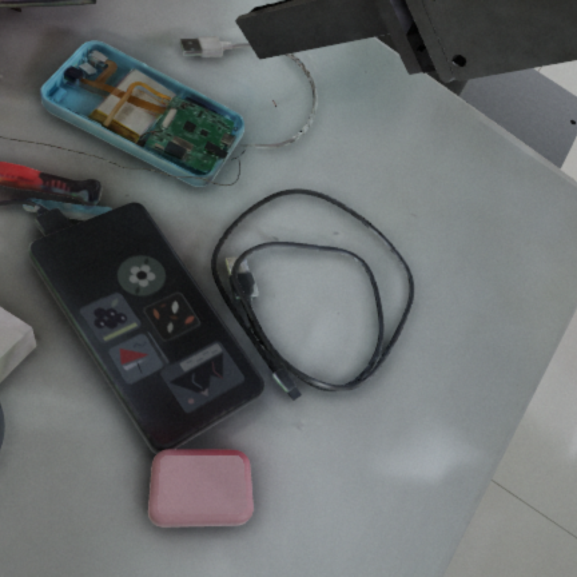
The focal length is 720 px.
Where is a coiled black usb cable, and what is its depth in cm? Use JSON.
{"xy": [246, 279], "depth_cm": 44.1}
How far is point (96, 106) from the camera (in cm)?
47.0
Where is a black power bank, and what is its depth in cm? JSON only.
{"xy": [163, 377], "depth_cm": 39.0}
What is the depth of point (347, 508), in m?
0.405
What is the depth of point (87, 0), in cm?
48.5
